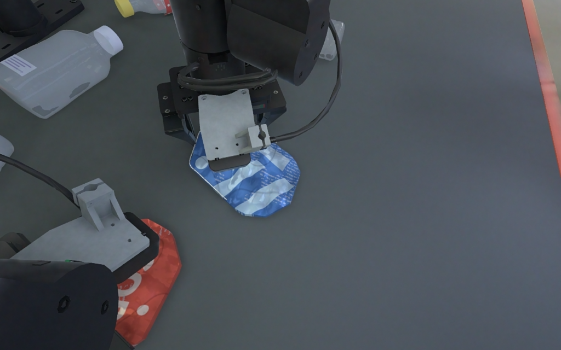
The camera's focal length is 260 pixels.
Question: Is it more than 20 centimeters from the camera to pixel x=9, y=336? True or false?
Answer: False.

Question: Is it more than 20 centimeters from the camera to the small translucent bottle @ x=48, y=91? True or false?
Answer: True.

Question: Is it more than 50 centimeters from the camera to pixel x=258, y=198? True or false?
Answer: False.

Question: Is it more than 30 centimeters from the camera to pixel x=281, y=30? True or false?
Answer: False.

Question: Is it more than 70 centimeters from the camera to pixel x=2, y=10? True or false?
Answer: False.

